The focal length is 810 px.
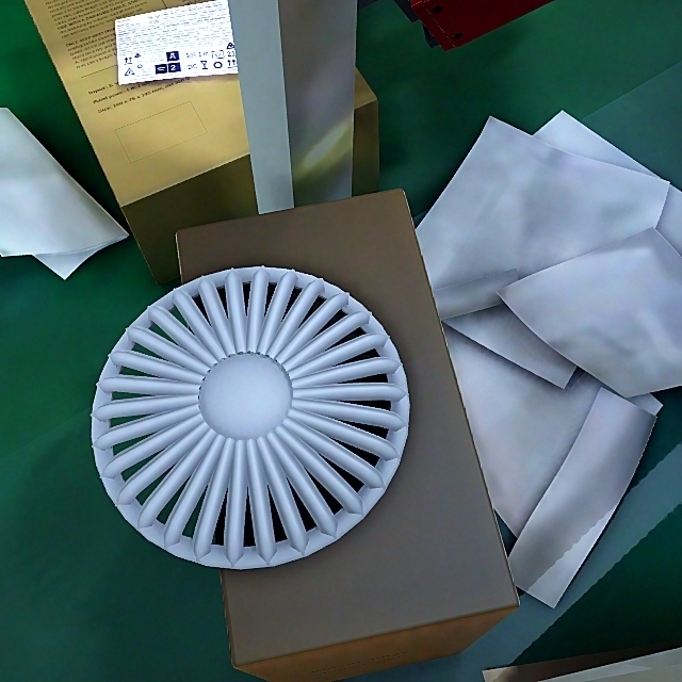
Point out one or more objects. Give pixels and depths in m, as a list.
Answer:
- fan guard (218,408): 0.291 m
- big brown carton (423,547): 0.279 m
- white paper sheets (612,323): 0.509 m

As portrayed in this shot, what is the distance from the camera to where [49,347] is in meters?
0.542

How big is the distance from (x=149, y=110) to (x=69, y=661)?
1.088 feet

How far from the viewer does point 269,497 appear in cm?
27.9

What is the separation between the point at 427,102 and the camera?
0.618m

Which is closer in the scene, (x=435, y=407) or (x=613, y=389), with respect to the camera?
(x=435, y=407)

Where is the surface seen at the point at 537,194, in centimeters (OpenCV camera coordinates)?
(13.6, -10.1, 56.2)

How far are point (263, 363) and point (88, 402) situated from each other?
0.265 metres

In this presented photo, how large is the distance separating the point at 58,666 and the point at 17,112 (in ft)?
1.341

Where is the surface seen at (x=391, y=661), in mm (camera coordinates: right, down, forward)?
(24, 153, 389)

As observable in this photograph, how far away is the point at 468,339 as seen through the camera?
533 mm

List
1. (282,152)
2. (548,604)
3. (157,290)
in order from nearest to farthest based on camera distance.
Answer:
(282,152), (548,604), (157,290)

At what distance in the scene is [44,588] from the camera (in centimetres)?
47.6

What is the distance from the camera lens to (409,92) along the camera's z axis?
62.3cm

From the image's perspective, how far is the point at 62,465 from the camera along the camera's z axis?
1.665 ft

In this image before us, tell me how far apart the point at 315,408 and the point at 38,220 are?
1.097 feet

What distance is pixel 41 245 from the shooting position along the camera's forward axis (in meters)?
0.533

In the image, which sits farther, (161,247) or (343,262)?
(161,247)
